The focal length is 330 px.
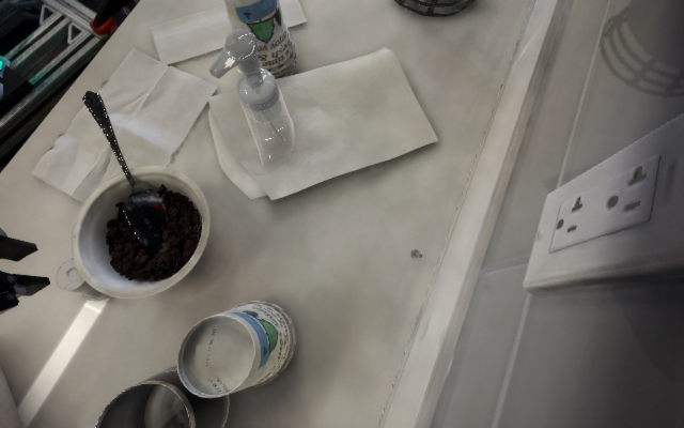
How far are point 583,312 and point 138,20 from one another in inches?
26.88

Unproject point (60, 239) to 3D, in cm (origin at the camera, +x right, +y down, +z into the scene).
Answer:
(-36.6, 3.3, 42.9)

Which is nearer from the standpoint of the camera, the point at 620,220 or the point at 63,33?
the point at 620,220

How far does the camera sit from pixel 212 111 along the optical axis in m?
0.466

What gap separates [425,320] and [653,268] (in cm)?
28.2

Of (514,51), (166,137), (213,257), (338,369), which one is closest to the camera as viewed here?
(338,369)

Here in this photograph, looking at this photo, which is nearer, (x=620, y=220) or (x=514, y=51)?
(x=620, y=220)

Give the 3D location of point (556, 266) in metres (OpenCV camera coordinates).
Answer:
(0.117, 0.029, 0.179)

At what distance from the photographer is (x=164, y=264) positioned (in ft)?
1.292

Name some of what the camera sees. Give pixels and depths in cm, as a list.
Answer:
- paper sheet (373,108): 47.6 cm
- folded white paper (208,39): 51.6 cm
- metal utensil (140,214): 40.2 cm

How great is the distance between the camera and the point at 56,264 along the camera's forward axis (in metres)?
0.419

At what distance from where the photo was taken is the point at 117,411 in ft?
0.948

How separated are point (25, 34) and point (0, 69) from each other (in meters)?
0.145

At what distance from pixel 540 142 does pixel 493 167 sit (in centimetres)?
7.8

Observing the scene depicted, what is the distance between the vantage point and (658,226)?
4.89 inches

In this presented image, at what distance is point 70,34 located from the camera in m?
0.598

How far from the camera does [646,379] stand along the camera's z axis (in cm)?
11.5

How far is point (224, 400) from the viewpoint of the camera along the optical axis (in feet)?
1.096
